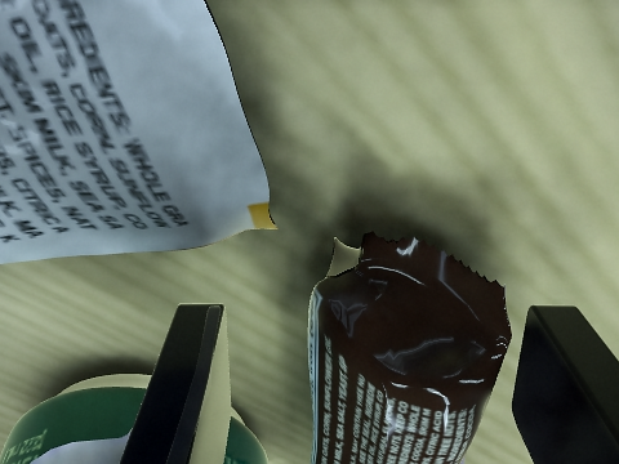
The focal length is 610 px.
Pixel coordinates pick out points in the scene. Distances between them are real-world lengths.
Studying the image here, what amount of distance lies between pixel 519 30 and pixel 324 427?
7.2 centimetres

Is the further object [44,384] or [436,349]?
[44,384]

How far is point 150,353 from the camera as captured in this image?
125 mm

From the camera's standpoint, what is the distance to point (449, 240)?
10.3cm

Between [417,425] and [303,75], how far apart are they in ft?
0.181

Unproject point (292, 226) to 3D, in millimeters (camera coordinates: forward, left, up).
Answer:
(101, 3, 1)

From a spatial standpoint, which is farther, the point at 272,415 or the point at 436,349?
the point at 272,415

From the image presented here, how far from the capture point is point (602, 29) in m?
0.078

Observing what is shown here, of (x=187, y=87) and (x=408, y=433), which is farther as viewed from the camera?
(x=408, y=433)

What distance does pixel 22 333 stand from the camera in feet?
0.395

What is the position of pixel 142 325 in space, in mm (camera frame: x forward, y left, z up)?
(119, 32, -18)

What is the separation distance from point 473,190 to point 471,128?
0.012 m

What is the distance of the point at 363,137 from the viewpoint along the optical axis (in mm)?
89

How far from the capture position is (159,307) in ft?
0.378

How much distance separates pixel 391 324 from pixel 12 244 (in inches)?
2.11

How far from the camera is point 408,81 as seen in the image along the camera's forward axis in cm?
8.3

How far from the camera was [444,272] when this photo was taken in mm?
90
